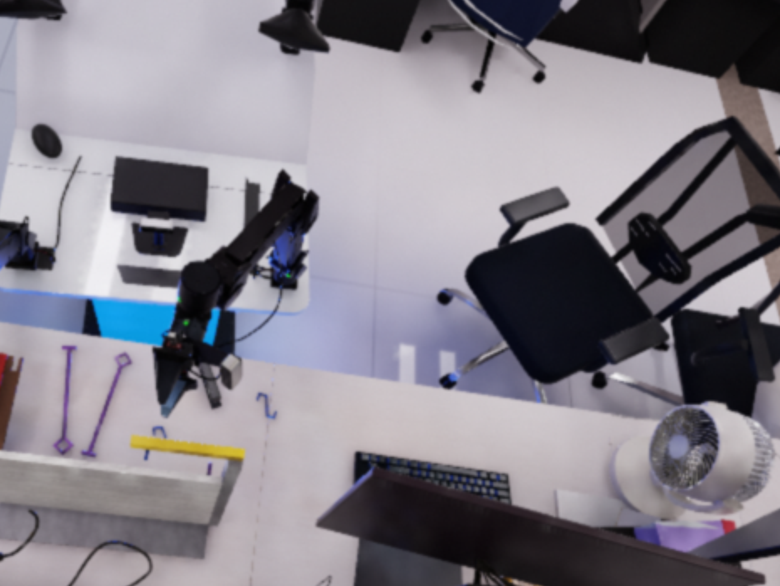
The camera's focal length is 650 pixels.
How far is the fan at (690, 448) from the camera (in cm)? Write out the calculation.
True size ≈ 23.0 cm
Endpoints: (687, 404), (696, 511)
Apparent size = √((696 - 687)² + (511 - 404)²) = 107 px
Distance from the camera = focal length · true size / apparent size = 650 · 23.0 / 107 = 139.7 cm
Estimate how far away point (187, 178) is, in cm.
163.2
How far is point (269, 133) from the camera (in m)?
1.75
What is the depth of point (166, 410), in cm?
99.3
